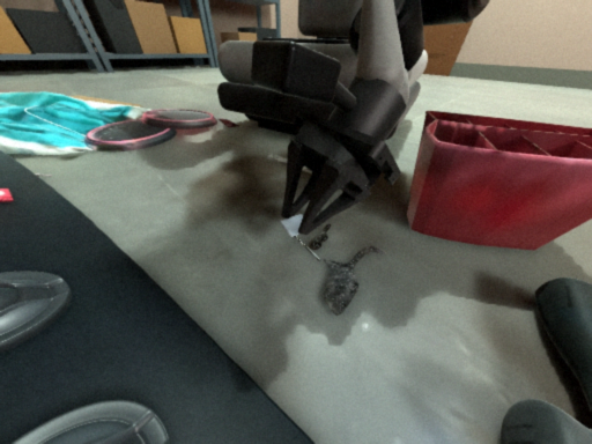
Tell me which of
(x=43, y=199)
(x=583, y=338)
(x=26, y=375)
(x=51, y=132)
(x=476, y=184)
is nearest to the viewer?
(x=26, y=375)

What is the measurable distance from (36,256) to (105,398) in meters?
0.182

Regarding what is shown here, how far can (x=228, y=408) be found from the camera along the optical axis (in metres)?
0.131

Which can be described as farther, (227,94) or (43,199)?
(227,94)

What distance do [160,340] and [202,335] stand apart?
31 millimetres

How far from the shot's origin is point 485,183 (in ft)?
0.685

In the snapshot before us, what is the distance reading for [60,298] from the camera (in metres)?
0.160

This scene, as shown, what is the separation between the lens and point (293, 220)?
8.86 inches

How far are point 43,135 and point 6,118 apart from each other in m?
0.105

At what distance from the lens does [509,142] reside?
248 mm

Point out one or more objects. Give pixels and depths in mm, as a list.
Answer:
- pink-rimmed grey disc (176, 115): 590 mm
- red plastic bin (497, 175): 200 mm

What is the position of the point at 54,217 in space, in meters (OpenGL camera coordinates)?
(-0.318, 0.005, -0.262)

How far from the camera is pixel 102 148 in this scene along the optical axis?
461 mm

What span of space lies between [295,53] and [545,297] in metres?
0.306

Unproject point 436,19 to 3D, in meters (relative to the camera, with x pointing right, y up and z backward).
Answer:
(0.123, 0.177, -0.173)

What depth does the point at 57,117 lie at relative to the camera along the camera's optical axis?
1.793 feet

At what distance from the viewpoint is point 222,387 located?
140 millimetres

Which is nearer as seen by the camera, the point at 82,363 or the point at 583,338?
the point at 82,363
